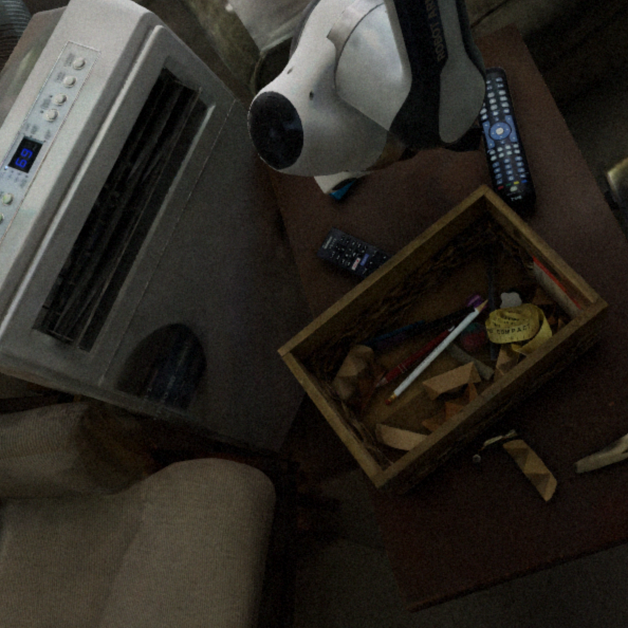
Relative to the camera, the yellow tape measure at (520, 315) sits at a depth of 856 mm.
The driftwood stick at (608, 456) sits 800 mm from the camera.
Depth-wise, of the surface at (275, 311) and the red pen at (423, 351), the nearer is the red pen at (423, 351).
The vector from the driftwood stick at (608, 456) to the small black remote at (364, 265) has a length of 368 mm.
